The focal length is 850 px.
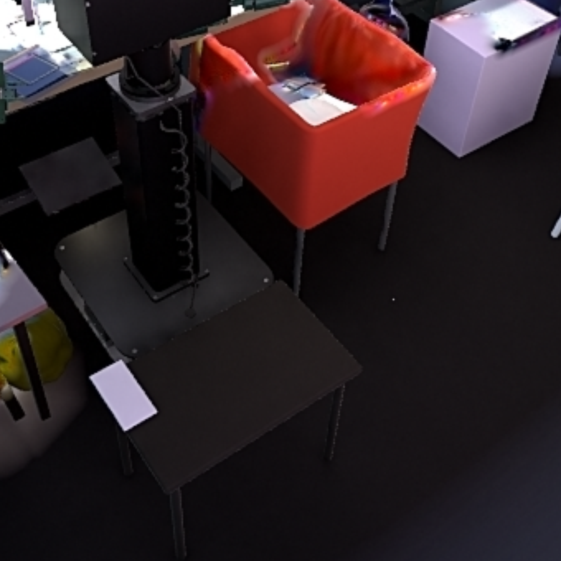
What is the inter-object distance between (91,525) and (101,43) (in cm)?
128.7

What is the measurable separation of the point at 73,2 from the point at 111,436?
1302mm

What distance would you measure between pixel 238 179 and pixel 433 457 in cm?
117.8

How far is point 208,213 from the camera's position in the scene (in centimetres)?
243.1

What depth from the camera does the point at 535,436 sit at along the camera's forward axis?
2.474m

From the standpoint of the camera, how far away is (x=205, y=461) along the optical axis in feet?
6.183

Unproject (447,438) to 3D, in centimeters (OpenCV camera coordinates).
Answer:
(46.6, 43.4, 245.7)

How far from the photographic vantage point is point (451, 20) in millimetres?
2961

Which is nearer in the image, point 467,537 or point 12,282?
point 12,282

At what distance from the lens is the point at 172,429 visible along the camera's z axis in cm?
192.7

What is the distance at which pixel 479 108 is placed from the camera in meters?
3.032

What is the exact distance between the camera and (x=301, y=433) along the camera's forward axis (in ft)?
8.013

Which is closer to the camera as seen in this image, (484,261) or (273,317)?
(273,317)

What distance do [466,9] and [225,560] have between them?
2030mm

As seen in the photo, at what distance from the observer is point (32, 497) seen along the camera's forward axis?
2284 millimetres

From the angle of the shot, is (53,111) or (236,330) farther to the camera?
(53,111)

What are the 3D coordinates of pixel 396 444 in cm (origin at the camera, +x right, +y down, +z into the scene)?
(32.1, 45.0, 243.6)
